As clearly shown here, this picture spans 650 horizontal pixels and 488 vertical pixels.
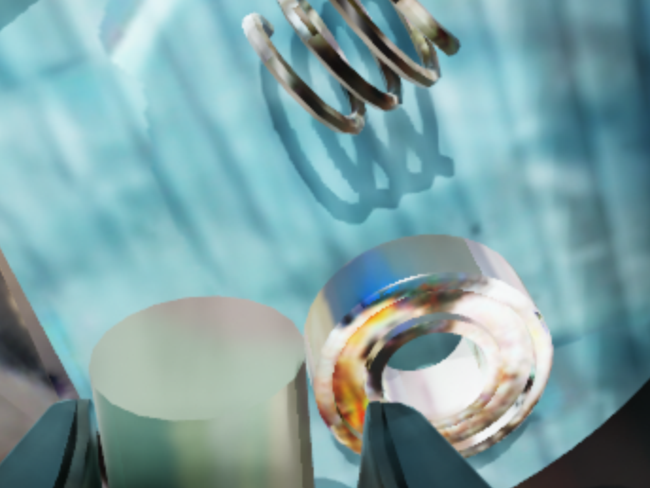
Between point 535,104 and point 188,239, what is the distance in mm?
50

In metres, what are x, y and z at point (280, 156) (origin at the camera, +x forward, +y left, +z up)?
(0.166, 0.006, 0.012)

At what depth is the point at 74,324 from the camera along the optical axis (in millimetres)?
174

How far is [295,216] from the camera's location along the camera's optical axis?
0.562 feet

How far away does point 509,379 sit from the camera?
0.584 feet

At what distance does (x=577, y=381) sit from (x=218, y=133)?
0.231 ft

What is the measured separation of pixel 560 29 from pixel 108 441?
0.097 meters

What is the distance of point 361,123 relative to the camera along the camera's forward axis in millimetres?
146

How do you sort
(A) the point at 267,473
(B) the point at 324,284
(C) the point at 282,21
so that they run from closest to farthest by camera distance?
(A) the point at 267,473, (C) the point at 282,21, (B) the point at 324,284

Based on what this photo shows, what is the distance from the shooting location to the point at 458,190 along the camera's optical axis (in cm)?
17.4

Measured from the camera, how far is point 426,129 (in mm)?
168

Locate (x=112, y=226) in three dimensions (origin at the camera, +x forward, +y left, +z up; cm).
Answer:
(16.7, 2.9, 0.2)

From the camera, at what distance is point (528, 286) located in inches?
7.24

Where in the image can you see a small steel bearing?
(499, 394)

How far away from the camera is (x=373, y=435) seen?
94mm

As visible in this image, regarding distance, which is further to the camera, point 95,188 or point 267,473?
point 95,188

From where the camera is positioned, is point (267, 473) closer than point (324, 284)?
Yes

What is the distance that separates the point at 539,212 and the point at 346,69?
5.2cm
